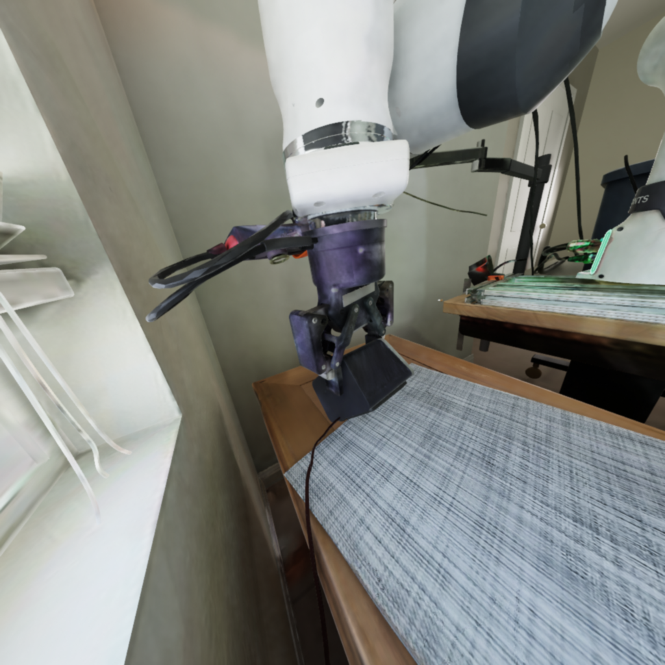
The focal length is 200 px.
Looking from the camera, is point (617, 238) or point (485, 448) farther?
point (617, 238)

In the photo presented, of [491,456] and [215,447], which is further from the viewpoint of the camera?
[215,447]

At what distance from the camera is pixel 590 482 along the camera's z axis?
7.98 inches

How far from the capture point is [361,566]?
163 mm

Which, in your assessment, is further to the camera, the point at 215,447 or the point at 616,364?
the point at 616,364

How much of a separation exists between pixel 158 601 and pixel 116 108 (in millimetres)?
570

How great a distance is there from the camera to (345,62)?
0.373 feet

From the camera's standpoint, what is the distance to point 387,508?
0.20 m

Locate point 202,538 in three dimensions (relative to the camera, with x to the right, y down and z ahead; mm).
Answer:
(-106, 168, 161)

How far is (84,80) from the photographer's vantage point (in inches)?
8.00

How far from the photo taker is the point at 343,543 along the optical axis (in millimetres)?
176

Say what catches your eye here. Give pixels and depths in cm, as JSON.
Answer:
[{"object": "power cord", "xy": [307, 499], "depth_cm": 18.3}]

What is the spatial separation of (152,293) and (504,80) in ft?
1.09

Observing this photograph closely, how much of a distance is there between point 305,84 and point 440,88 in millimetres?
95

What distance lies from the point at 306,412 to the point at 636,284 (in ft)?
2.33

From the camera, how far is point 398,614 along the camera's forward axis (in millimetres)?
140

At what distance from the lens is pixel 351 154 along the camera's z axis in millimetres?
94

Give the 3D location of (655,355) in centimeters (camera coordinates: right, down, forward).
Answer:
(49.9, 3.6, 30.6)
